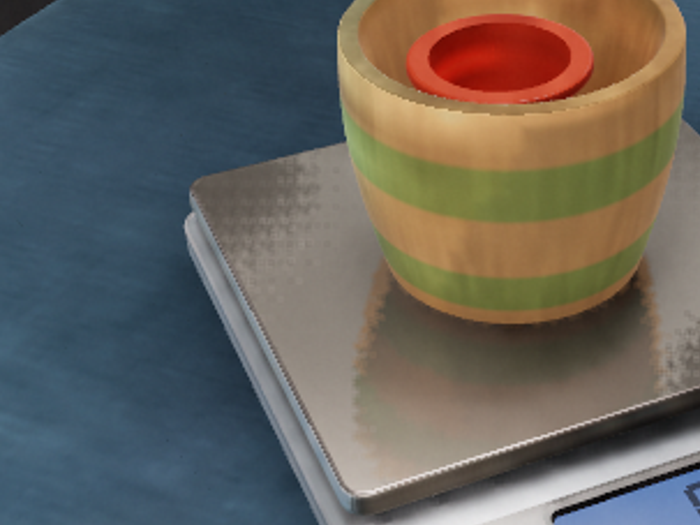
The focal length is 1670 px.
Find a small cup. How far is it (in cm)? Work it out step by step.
Location: (532, 213)
Endpoints: (346, 137), (678, 137)
Size in the image = 678 - 346 = 332 px
Real size ≈ 5.5 cm
Depth = focal length · real size / size in the image = 1670 · 5.5 / 332 = 27.7 cm
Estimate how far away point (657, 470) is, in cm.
26.6
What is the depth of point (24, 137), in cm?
37.4
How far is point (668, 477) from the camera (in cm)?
26.6
